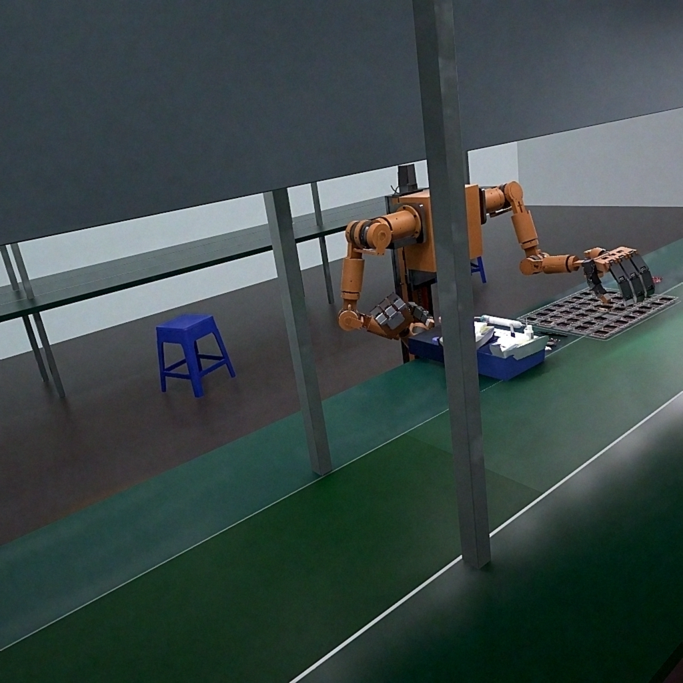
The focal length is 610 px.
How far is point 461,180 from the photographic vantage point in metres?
0.879

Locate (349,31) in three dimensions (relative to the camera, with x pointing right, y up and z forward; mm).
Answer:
(13, 514, 1010)

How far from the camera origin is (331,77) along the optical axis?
1005mm

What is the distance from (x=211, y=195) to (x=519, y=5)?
0.803m

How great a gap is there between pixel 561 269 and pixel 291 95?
1820 millimetres

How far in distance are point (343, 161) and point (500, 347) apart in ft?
3.288

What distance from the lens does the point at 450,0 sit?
80.5 cm

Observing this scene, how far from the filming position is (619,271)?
2087 millimetres

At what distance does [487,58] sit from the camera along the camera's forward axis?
122.0 centimetres

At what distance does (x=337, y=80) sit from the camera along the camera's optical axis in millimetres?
1014

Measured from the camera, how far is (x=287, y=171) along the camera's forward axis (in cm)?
98.6

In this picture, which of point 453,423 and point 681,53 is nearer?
point 453,423

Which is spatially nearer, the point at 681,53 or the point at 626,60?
the point at 626,60

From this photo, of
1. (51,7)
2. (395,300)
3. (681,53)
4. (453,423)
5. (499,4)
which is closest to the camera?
(51,7)

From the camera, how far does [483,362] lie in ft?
6.078

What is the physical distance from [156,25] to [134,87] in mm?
89

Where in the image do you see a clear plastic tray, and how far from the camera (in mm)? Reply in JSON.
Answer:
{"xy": [614, 314], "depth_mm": 2201}

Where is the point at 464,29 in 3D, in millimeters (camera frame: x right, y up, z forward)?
(236, 599, 1168)
